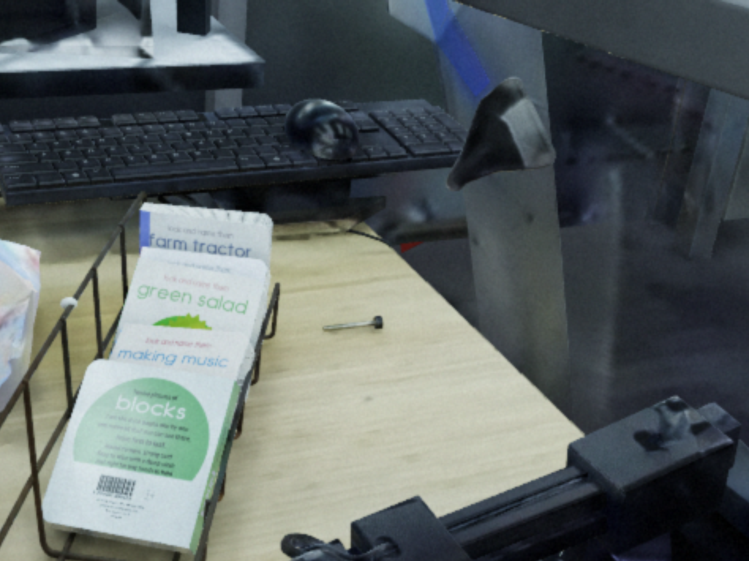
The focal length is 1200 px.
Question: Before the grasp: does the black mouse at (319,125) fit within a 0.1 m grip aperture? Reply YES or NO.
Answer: YES.

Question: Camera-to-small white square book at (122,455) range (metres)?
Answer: 0.667 m.

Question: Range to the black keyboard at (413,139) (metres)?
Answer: 1.075 m.

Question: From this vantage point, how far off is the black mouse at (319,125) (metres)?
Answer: 1.008 m.

